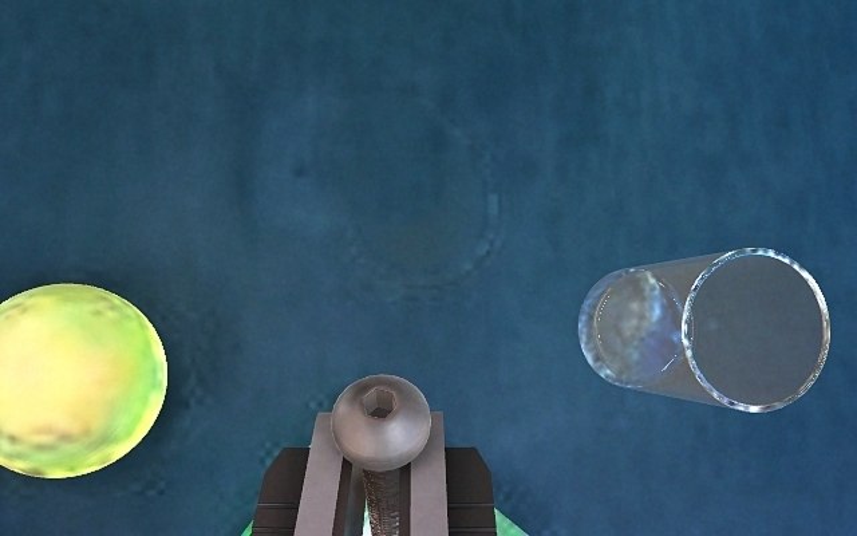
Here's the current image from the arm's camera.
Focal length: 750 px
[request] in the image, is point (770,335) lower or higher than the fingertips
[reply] higher
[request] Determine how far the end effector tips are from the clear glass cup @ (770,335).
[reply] approx. 0.215 metres
